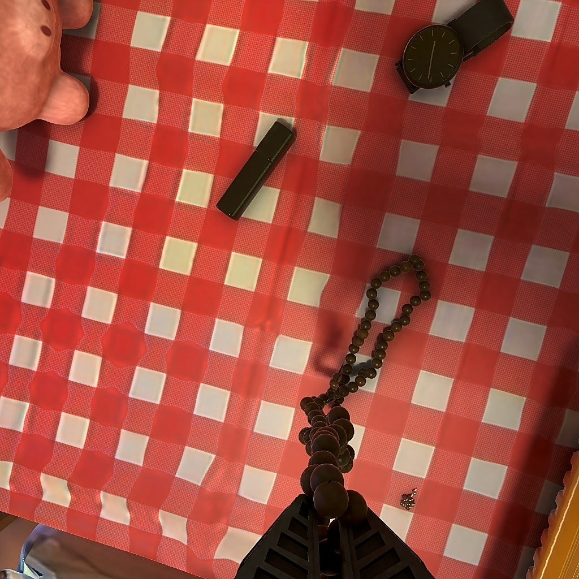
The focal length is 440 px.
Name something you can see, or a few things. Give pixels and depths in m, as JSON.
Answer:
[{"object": "long dark block", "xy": [276, 136], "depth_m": 0.307}, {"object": "brown bead necklace", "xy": [323, 468], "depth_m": 0.104}]

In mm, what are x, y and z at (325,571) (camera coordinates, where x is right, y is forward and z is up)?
(9, 106, -68)

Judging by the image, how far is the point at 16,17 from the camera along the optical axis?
253 millimetres

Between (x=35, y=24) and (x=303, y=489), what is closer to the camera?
(x=303, y=489)

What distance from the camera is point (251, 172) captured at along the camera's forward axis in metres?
0.310

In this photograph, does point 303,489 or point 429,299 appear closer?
point 303,489

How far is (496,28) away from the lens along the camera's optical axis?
0.876 feet

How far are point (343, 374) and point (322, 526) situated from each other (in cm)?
19.0

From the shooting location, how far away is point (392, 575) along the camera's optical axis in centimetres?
9.2

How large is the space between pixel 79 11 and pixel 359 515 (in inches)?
14.02

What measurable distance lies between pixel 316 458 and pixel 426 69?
0.267 m

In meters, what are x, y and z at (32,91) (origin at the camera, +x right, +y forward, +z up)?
(-0.164, 0.284, 0.126)

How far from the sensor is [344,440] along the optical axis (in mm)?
143

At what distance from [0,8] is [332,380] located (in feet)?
0.923

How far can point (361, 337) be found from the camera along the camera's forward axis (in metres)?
0.316

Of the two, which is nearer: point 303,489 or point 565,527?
point 303,489

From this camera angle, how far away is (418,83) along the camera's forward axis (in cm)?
29.1

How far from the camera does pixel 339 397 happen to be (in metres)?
0.311
